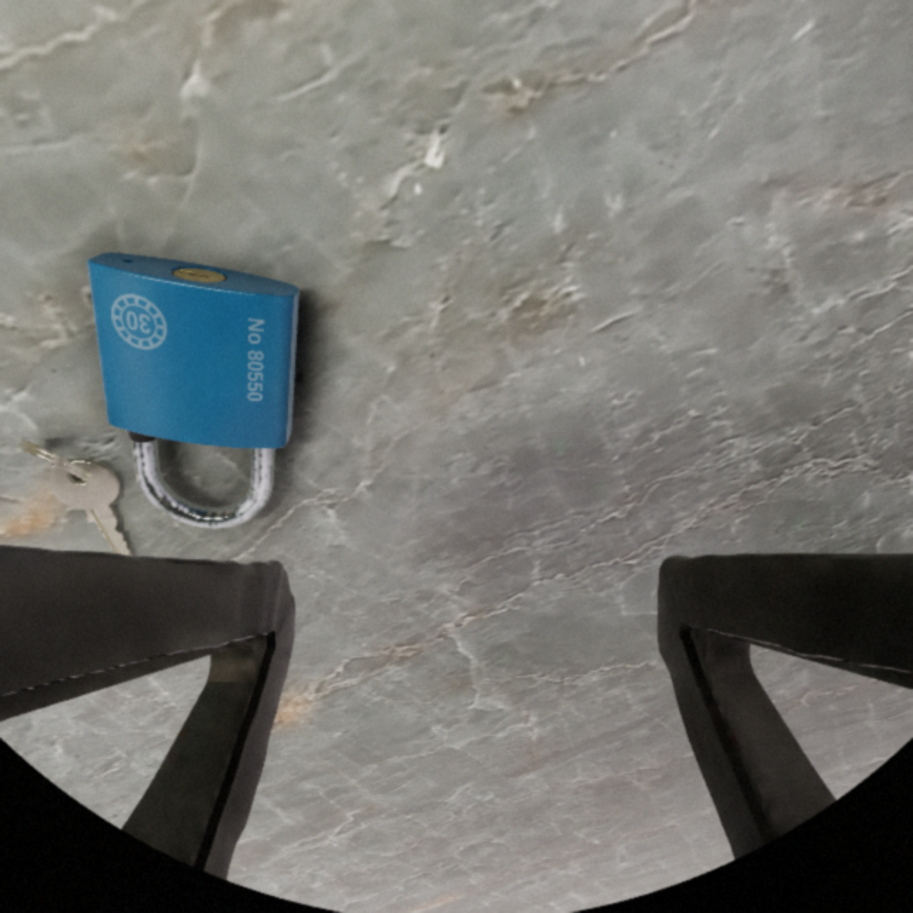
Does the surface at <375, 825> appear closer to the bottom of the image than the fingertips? yes
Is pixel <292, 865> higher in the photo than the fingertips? no
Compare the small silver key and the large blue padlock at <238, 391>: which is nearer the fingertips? large blue padlock
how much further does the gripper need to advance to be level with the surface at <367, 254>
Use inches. 1.5
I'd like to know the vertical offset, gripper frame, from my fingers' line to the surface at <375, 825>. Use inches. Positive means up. -6.0
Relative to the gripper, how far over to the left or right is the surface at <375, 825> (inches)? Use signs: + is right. -1.5
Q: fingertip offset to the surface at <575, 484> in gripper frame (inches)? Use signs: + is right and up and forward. [1.1, 0.3, 2.6]
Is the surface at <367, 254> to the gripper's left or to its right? left
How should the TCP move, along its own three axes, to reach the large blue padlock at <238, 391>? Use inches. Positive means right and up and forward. [-1.9, 1.3, 1.2]
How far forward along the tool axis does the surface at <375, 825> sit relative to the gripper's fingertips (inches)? 4.8
